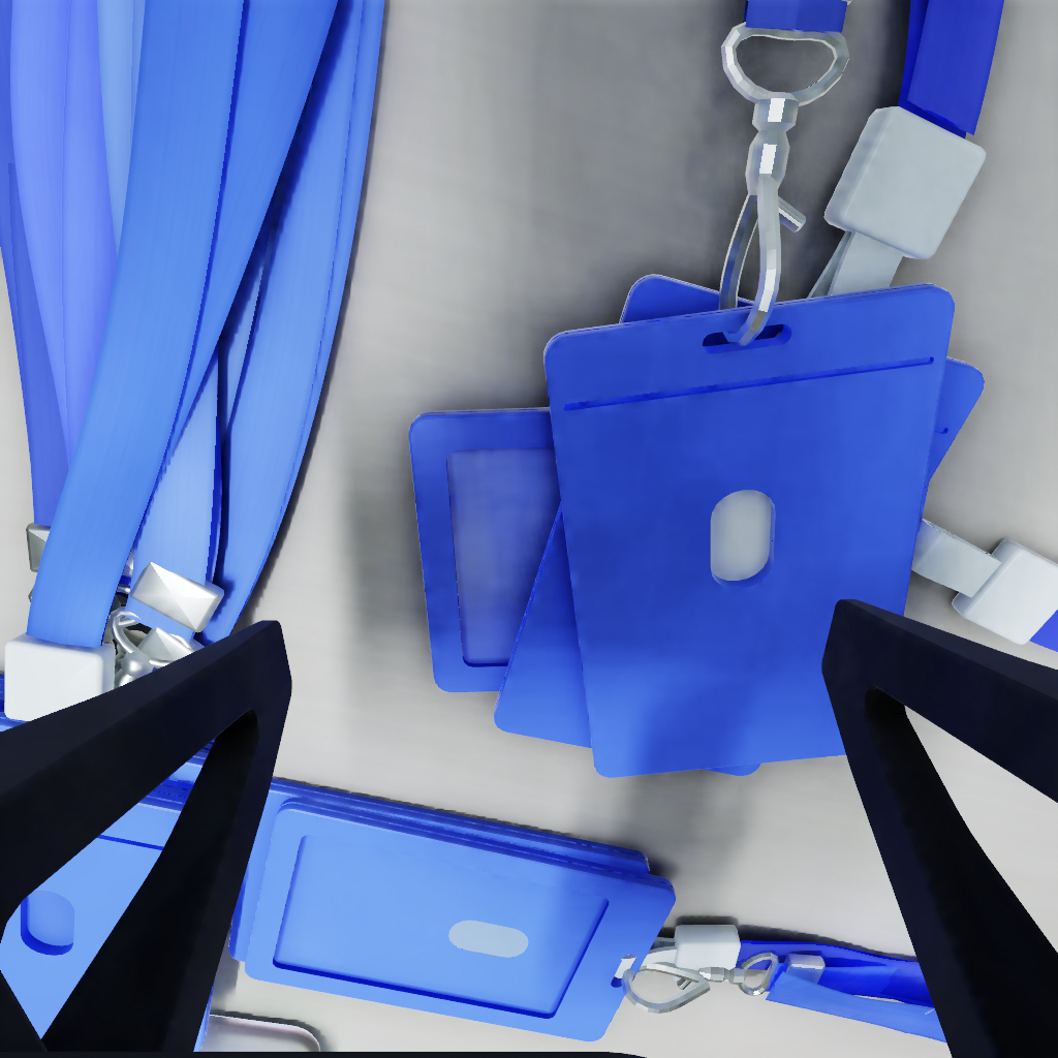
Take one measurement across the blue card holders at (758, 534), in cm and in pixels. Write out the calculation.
Actual size ≈ 6.9 cm
Edge pixels: (568, 558), (920, 514)
Apparent size = √((920 - 568)² + (558 - 514)²) = 355 px
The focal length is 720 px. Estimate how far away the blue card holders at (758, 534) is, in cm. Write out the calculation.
Distance = focal length · actual size / apparent size = 720 · 6.9 / 355 = 14.0 cm
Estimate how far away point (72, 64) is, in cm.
11.8
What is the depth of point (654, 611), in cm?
15.1
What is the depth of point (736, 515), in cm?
14.3
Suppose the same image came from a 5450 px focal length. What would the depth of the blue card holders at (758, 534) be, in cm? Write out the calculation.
Distance = focal length · actual size / apparent size = 5450 · 6.9 / 355 = 105.9 cm
